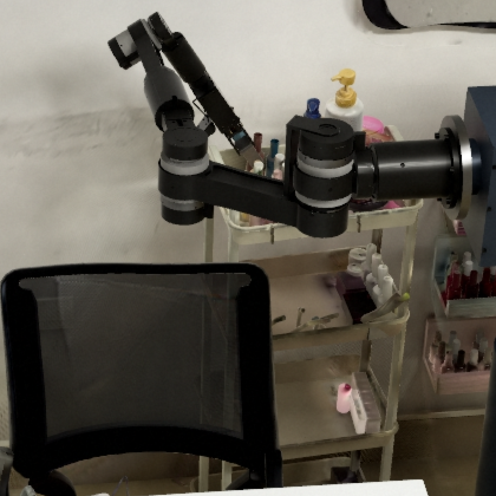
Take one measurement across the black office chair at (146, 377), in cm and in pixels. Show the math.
Real size ≈ 46.2 cm
Opposite edges: (7, 386), (273, 369)
Apparent size = √((273 - 7)² + (386 - 369)²) = 267 px
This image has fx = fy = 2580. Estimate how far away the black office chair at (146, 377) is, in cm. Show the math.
Distance = focal length · real size / apparent size = 2580 · 46.2 / 267 = 446.4 cm
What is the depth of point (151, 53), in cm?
438.4
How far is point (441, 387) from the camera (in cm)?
512.9
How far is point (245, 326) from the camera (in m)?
4.456
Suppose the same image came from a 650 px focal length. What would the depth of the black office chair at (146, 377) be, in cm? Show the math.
Distance = focal length · real size / apparent size = 650 · 46.2 / 267 = 112.5 cm
